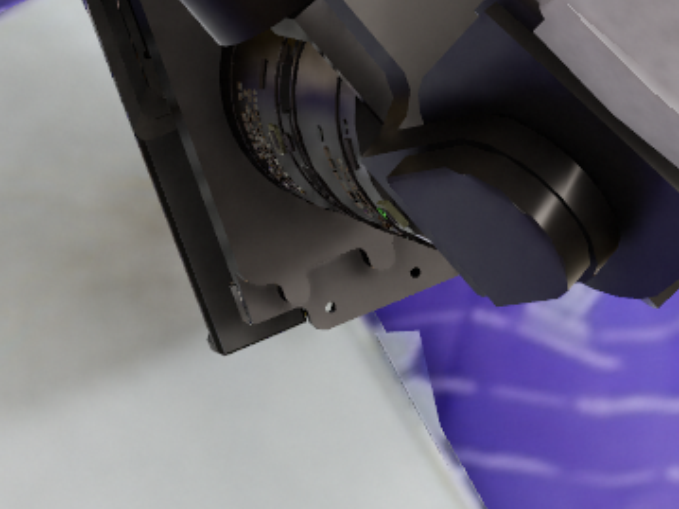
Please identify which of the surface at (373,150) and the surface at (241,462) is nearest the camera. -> The surface at (373,150).
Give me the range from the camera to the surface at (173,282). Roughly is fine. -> 42 inches.
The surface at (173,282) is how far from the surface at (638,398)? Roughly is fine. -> 4 inches.
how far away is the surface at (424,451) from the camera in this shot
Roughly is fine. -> 41 inches.
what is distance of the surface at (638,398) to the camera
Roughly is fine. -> 41 inches.
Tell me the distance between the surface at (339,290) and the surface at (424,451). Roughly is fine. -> 3 inches.
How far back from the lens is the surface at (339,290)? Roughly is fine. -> 38 inches.
